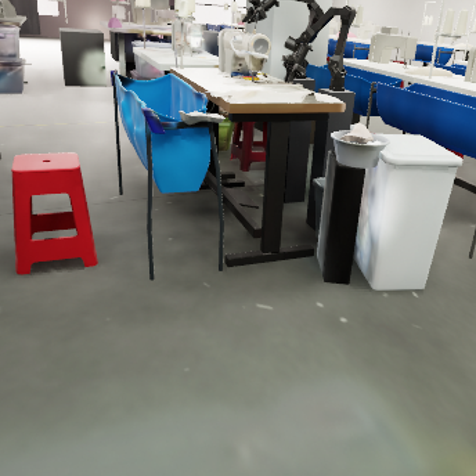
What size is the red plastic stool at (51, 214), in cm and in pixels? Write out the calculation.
True size: about 48.4 cm
Opposite edges: (44, 153), (56, 259)
Size in the image = sqrt((56 - 44)^2 + (259 - 153)^2) = 107 px
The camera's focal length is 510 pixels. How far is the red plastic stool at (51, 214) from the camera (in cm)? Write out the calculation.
Depth = focal length * true size / size in the image = 510 * 48.4 / 107 = 230.7 cm
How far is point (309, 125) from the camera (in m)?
3.089
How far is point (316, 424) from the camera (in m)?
1.541
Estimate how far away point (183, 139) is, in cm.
213.0
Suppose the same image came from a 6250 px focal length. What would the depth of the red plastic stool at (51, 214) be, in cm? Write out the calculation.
Depth = focal length * true size / size in the image = 6250 * 48.4 / 107 = 2827.1 cm
